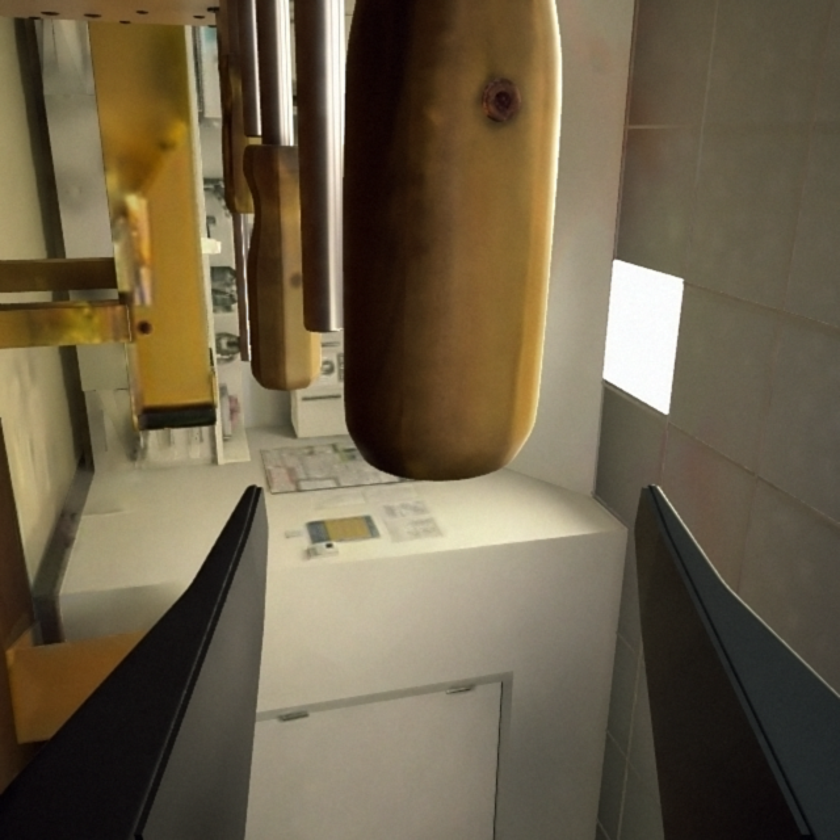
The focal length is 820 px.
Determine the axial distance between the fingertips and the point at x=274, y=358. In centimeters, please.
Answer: Approximately 24.9 cm.
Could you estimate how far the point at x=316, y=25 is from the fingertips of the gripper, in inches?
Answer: Approximately 6.7 in.
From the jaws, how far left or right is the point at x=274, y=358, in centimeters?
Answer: 8.2 cm left.
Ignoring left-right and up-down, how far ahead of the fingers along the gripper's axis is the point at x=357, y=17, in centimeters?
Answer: Approximately 0.8 cm.
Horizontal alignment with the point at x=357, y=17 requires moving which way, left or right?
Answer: Left.
